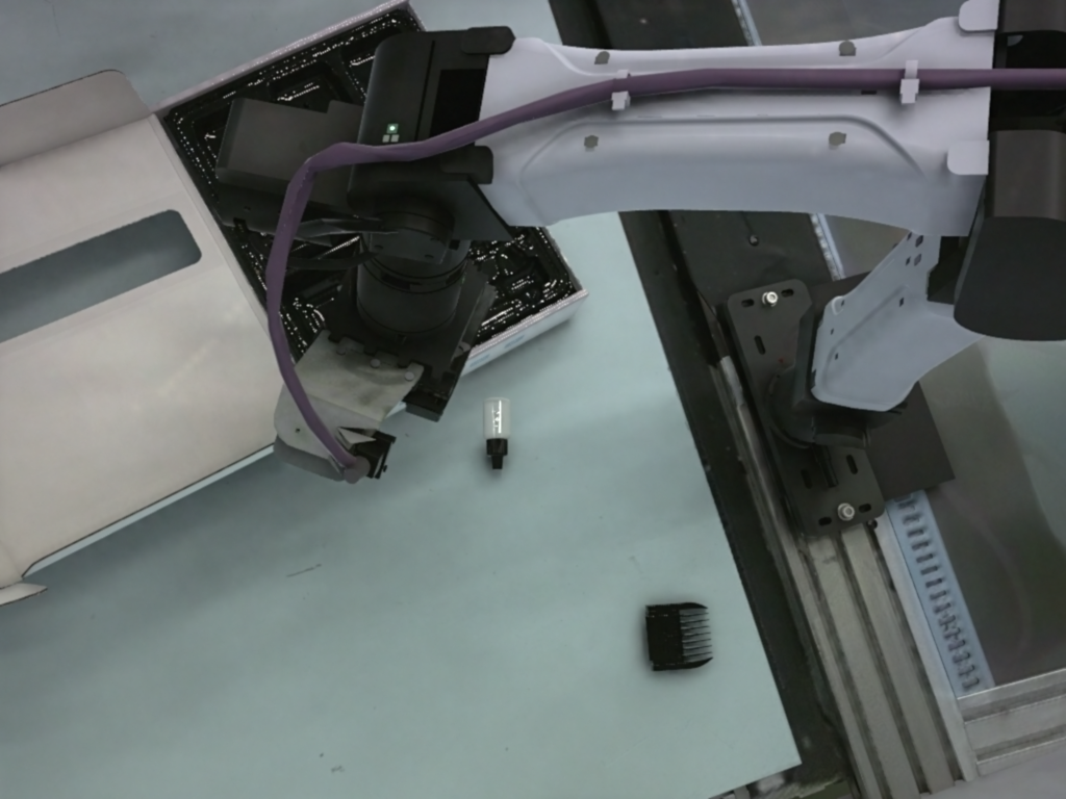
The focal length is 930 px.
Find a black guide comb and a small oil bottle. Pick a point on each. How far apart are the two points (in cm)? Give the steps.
Black guide comb: at (666, 647), depth ≈ 69.1 cm
Small oil bottle: at (501, 411), depth ≈ 70.1 cm
Difference in the image plane ≈ 21.5 cm
Depth difference = 70.1 - 69.1 = 1.0 cm
Straight-line distance = √(difference in the image plane² + depth difference²) = √(21.5² + 1.0²) = 21.5 cm
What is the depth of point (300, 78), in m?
0.706
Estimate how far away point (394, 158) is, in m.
0.360
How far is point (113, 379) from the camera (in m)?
0.610
